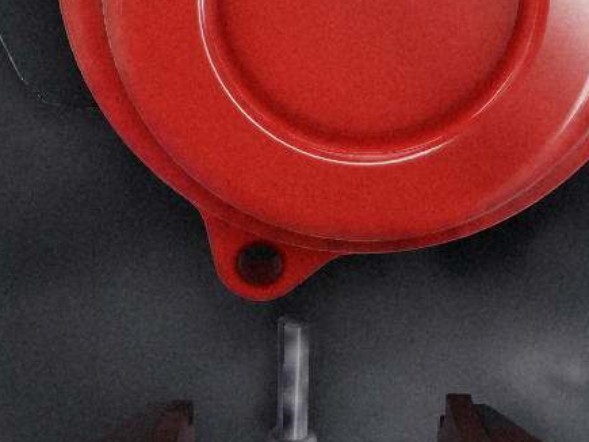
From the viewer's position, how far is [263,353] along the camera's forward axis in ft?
0.64

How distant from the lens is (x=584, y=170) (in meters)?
0.18

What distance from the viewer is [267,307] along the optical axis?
191mm

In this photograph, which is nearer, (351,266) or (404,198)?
(404,198)

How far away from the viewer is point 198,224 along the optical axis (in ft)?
0.61

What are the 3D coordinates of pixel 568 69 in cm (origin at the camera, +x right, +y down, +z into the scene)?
(2.6, -1.4, 14.7)

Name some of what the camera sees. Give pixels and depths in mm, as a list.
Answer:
- screw (289, 439): 192 mm

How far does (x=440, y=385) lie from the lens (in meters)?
0.20

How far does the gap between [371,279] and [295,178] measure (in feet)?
0.13

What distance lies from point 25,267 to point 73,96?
0.096ft

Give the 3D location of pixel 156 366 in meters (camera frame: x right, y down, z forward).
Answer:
(-0.017, 0.018, 0.195)

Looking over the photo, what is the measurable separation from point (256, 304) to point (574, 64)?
0.194 ft

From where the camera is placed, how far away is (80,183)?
0.605 feet

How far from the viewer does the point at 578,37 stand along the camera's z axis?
0.478ft

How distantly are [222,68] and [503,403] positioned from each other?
0.229 ft

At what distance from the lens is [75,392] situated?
196 mm
